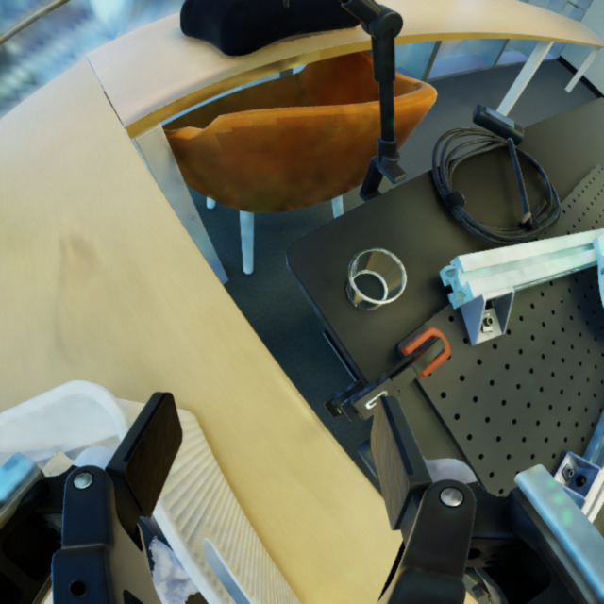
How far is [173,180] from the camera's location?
0.54 meters

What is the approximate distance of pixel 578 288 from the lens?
29.1 centimetres

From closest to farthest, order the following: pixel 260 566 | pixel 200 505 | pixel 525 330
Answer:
1. pixel 200 505
2. pixel 260 566
3. pixel 525 330

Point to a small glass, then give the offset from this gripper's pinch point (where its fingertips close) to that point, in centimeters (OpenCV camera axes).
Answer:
[380, 278], offset (8.2, -5.7, 17.9)

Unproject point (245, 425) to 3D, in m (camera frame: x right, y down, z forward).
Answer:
(-0.052, 0.113, 0.270)

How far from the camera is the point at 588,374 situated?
260mm

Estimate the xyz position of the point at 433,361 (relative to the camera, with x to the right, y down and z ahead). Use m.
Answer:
(0.113, 0.051, 0.249)

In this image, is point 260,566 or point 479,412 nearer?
point 260,566

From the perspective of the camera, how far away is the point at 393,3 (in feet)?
1.94

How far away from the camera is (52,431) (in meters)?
0.15

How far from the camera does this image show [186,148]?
474 millimetres

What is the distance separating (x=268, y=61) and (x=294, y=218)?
30.11 inches

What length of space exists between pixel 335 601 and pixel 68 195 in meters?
0.59

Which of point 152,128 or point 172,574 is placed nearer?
point 172,574

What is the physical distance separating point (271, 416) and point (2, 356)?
1.173 feet

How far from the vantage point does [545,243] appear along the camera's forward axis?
262 mm

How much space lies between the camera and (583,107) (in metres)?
0.46

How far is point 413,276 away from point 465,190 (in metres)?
0.15
